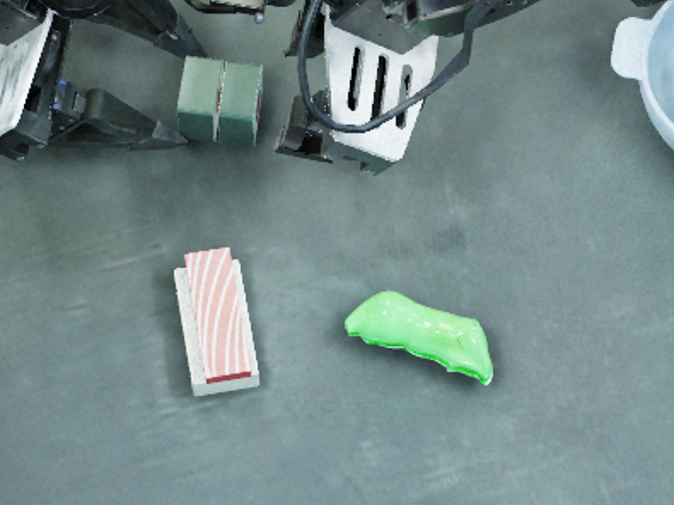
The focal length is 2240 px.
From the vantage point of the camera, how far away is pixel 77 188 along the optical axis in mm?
1321

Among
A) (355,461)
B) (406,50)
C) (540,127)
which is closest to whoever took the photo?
(406,50)

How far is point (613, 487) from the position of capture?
1.257 meters

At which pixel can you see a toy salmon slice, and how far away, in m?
(215, 263), 1.269 m

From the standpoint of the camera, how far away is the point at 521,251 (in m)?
1.312

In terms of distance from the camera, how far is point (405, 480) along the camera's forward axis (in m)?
1.256

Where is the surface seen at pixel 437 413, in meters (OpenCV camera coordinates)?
(0.057, 0.092, 1.272)

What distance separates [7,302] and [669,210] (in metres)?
0.391

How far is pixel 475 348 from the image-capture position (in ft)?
4.112

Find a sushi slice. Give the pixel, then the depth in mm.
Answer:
(243,115), 1301 mm

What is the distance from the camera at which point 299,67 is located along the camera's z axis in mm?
1112

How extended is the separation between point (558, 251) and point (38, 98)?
314 mm

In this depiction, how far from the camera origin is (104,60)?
1354mm

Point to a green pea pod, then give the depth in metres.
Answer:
[451,343], 1.254 metres

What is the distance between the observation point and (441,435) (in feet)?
4.156

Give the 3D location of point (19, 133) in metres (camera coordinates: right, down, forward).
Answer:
(-0.173, -0.065, 1.230)

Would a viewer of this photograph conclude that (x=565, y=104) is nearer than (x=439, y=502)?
No

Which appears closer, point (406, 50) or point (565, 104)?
point (406, 50)

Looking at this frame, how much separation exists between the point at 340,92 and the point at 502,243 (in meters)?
0.196

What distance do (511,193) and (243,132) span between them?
0.162m
